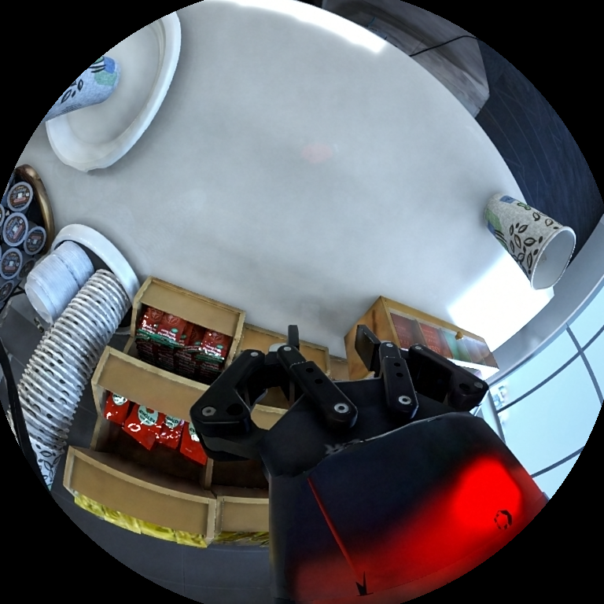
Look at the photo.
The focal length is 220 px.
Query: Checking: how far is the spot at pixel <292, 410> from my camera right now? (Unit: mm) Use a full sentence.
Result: The spot at pixel <292, 410> lies at roughly 77 millimeters from the camera.
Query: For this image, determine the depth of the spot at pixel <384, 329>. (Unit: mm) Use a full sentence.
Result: From where the picture was taken, the spot at pixel <384, 329> is about 274 millimeters away.
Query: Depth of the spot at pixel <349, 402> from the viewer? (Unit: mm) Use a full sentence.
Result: The distance between the lens and the spot at pixel <349, 402> is 73 millimeters.
